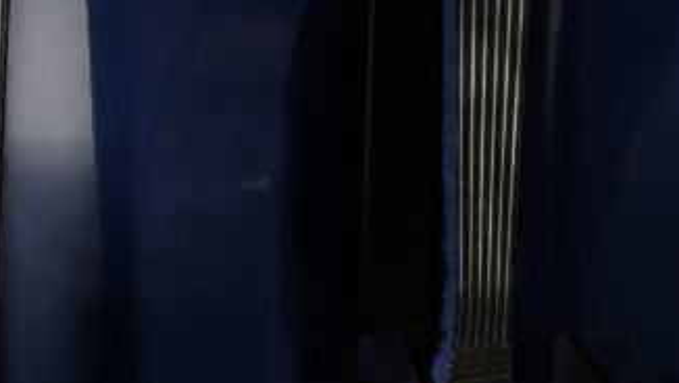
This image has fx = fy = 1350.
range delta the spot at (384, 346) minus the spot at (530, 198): -5cm
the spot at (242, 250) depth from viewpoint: 18cm
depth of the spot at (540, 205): 20cm
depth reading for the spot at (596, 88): 19cm
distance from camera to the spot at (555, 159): 20cm
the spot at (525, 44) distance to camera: 19cm
